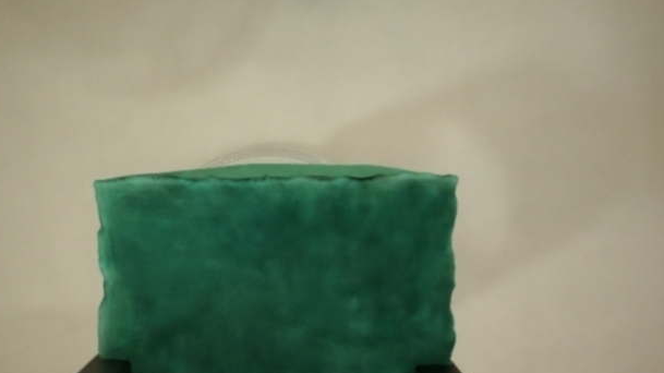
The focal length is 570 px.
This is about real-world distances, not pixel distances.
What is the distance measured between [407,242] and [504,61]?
0.135 metres

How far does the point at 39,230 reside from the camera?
0.201 meters

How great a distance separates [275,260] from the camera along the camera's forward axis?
0.094 meters

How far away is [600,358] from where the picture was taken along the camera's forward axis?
8.55 inches

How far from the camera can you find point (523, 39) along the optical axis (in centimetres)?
20.9

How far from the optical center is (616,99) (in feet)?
0.696

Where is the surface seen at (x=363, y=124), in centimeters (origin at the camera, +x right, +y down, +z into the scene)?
(1.1, -2.2, 20.7)

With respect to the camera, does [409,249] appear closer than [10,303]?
Yes

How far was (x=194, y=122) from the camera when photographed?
203 mm

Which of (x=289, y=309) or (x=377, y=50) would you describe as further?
(x=377, y=50)

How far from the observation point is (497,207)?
21.1 cm

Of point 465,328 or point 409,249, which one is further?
point 465,328

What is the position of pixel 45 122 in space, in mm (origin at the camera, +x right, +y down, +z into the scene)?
(-102, -23, 199)

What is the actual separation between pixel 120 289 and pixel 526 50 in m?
0.169

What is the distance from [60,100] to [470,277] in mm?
161

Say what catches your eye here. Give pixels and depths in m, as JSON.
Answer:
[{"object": "green sponge", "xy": [302, 287], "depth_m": 0.094}]

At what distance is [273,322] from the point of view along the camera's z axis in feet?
0.307

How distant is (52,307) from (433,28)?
170mm
